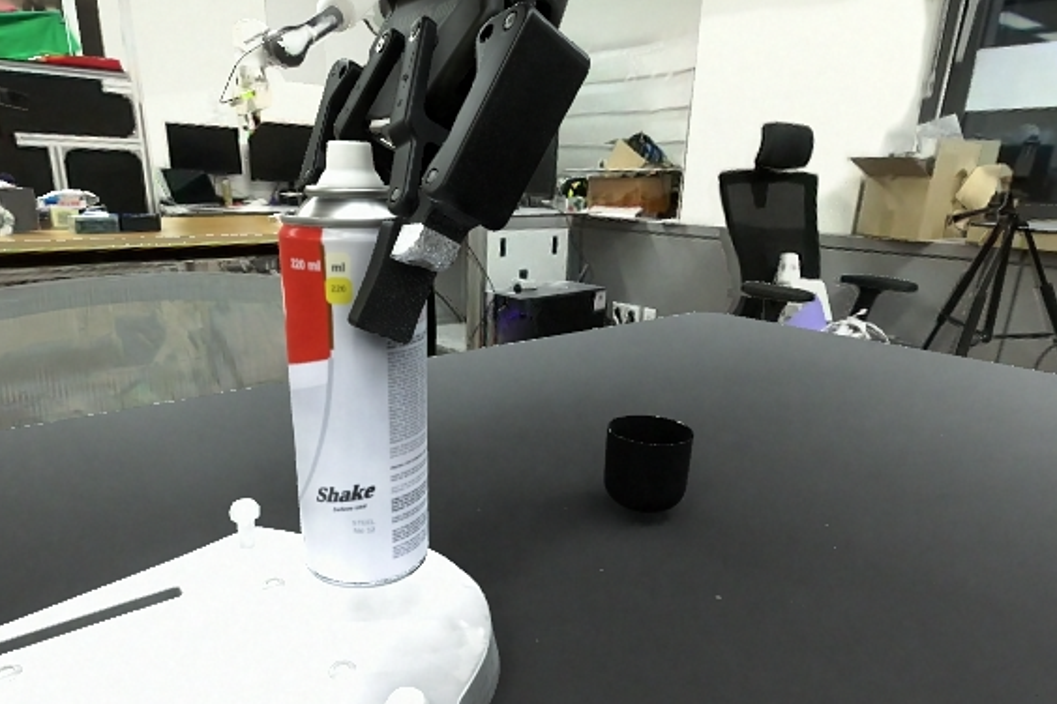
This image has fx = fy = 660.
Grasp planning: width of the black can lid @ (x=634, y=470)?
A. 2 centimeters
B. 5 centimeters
B.
